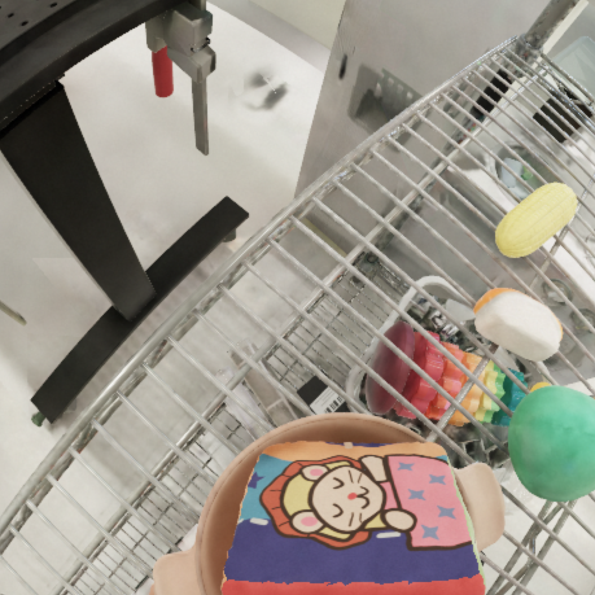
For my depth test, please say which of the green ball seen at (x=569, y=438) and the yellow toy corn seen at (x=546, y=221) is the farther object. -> the yellow toy corn
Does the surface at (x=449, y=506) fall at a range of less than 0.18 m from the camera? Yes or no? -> yes
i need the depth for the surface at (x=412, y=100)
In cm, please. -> 60.5 cm
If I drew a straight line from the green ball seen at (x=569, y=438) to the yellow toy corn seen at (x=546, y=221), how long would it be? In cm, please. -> 14.3 cm
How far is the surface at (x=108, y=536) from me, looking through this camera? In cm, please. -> 18.7 cm
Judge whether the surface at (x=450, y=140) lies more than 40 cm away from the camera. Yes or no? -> no
